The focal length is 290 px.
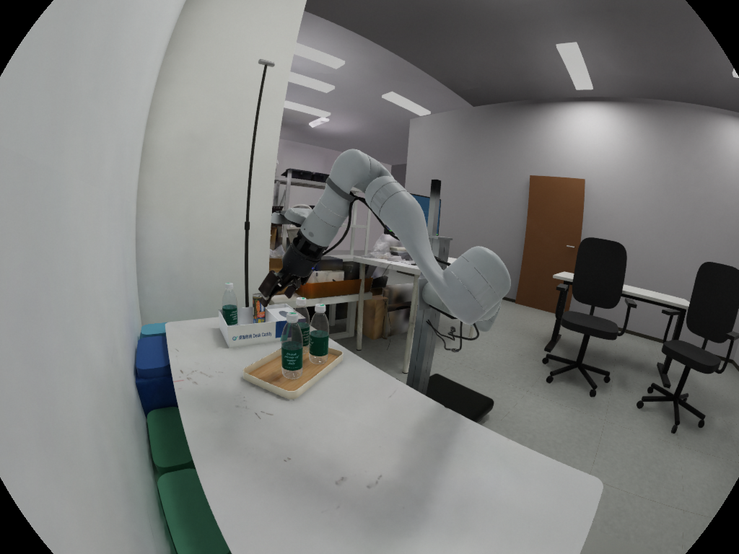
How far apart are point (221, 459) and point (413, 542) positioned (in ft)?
1.228

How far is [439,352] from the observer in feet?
7.519

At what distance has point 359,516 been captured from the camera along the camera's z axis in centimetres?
35.3

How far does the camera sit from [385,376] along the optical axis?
2.764 ft

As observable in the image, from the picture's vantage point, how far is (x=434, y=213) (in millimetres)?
1140

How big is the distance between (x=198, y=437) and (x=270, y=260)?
1.466 metres

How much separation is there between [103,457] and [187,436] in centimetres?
23.8

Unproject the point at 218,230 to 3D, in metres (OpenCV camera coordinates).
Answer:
(-0.831, -0.256, 1.432)

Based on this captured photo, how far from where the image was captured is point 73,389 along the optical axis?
0.675 feet

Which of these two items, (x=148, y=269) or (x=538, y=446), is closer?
(x=538, y=446)

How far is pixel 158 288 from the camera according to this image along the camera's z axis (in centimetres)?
125.2

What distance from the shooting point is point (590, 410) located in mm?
1363

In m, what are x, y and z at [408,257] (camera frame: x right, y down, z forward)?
(0.290, -0.141, 2.118)

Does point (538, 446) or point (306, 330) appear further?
point (538, 446)

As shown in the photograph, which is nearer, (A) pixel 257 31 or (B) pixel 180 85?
(B) pixel 180 85

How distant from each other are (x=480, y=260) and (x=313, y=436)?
19.04 inches

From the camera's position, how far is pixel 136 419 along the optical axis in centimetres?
56.2
